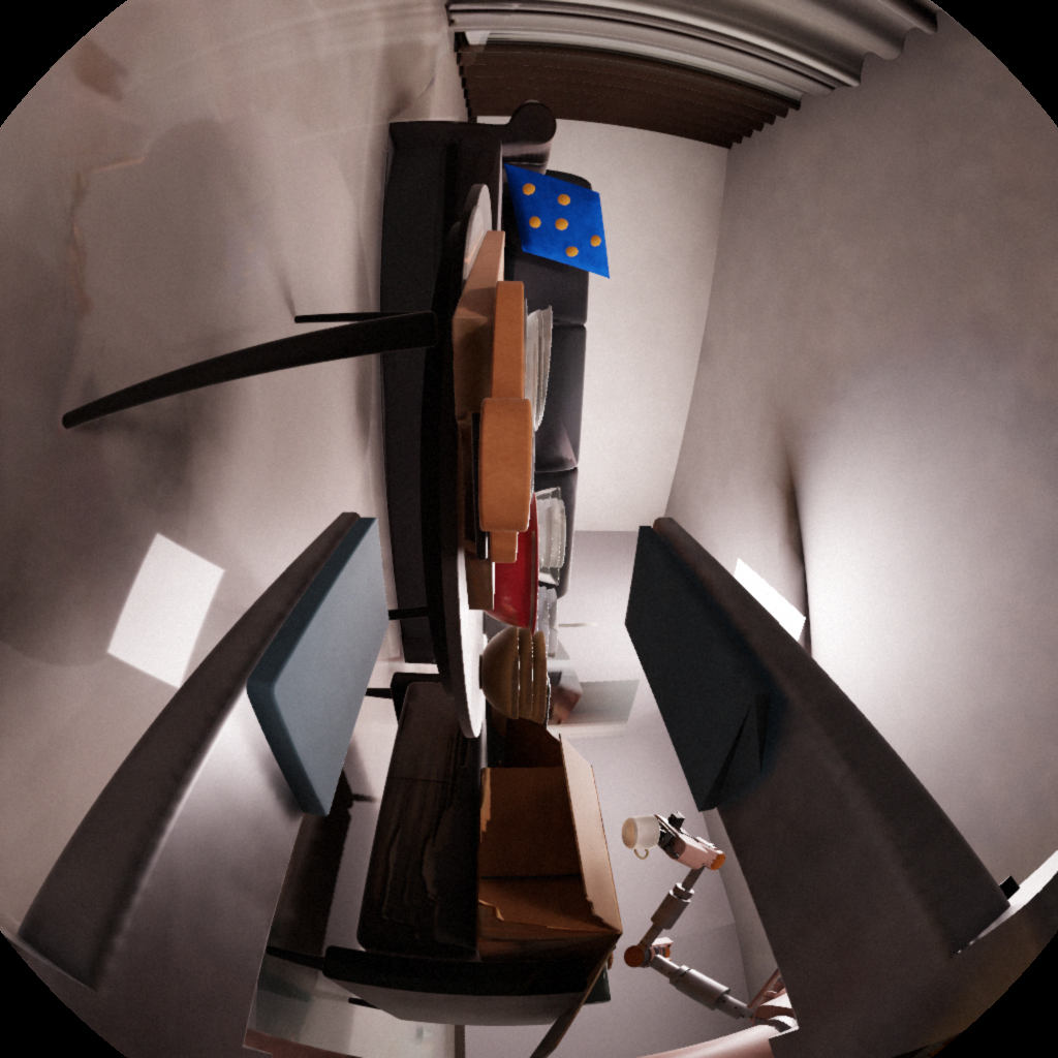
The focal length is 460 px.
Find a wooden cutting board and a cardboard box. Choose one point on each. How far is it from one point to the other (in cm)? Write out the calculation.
Wooden cutting board: at (501, 514), depth ≈ 13.4 cm
Cardboard box: at (522, 836), depth ≈ 73.6 cm
Gap in the image plane ≈ 58.9 cm
Depth gap = 73.6 − 13.4 = 60.2 cm
Total distance = √(gap in the image plane² + depth gap²) = √(58.9² + 60.2²) = 84.2 cm
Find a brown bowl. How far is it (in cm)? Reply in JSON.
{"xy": [503, 690], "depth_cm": 55.7}
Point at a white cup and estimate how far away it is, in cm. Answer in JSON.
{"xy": [645, 826], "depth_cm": 69.6}
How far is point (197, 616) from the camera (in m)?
0.565
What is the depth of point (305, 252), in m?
0.829
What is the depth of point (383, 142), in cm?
117.5
